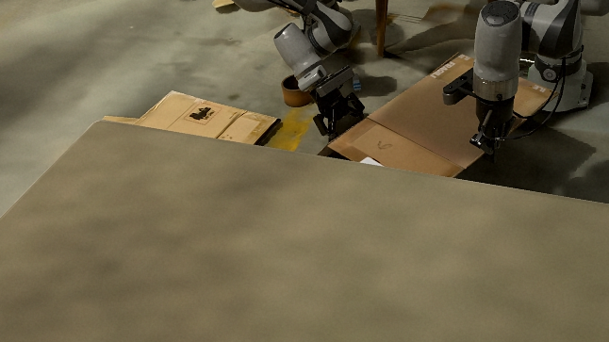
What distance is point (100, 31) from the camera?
101.58 inches

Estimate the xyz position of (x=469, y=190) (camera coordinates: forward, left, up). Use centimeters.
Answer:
(74.2, -17.5, -2.1)

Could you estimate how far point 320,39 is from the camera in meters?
1.904

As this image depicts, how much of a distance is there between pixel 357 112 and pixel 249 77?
456 mm

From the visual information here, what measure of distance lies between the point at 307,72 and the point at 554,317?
4.377 feet

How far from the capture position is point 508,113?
1.390m

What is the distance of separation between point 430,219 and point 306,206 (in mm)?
133

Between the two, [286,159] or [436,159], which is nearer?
[286,159]

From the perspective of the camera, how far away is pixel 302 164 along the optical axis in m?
0.810

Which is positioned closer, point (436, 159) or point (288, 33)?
point (436, 159)

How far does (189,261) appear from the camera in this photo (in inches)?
28.31

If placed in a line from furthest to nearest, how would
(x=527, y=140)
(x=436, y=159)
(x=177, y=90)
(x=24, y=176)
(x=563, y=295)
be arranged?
(x=177, y=90) → (x=24, y=176) → (x=527, y=140) → (x=436, y=159) → (x=563, y=295)

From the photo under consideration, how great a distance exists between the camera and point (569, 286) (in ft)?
2.073

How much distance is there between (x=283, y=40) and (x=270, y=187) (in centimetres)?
114.4

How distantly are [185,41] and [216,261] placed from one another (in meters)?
1.841

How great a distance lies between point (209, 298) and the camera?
0.679 metres

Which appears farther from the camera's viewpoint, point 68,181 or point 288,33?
point 288,33

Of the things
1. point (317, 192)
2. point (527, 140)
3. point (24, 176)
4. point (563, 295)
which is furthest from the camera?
point (24, 176)

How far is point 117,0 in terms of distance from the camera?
2.759m

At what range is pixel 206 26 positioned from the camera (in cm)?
250.6

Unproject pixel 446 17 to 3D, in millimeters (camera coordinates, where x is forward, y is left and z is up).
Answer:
(2345, -479, 519)

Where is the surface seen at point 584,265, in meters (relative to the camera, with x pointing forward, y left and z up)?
(0.648, -0.261, -0.088)

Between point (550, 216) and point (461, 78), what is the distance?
2.568 feet
